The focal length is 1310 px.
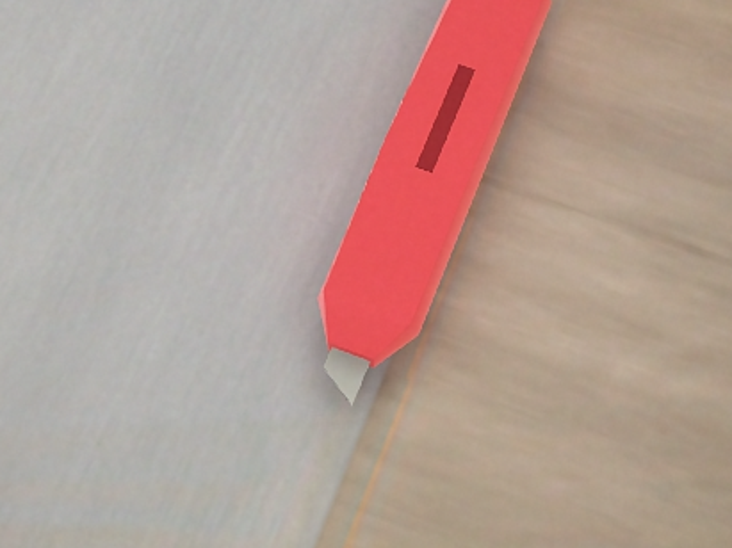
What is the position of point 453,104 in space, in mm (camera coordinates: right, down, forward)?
(25, -48, 372)

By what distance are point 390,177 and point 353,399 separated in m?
0.063

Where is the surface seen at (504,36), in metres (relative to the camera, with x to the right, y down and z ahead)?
(0.040, -0.069, 0.381)

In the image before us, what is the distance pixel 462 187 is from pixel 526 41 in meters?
0.052

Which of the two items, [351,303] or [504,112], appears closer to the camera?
[351,303]

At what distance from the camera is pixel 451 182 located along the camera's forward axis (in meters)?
0.363

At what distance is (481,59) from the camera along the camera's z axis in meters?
0.378

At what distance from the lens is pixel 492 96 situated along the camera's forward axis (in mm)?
373

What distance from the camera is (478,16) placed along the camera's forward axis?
383 mm

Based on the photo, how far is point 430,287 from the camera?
35.5cm

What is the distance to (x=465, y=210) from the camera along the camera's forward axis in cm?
36.7

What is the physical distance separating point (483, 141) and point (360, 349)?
0.069 metres

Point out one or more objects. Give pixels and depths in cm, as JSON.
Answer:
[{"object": "red utility knife", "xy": [485, 66], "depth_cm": 37.7}]

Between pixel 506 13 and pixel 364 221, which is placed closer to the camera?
pixel 364 221

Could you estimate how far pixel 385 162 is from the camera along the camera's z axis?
0.365 metres

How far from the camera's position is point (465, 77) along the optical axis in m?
0.375

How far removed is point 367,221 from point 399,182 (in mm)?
15
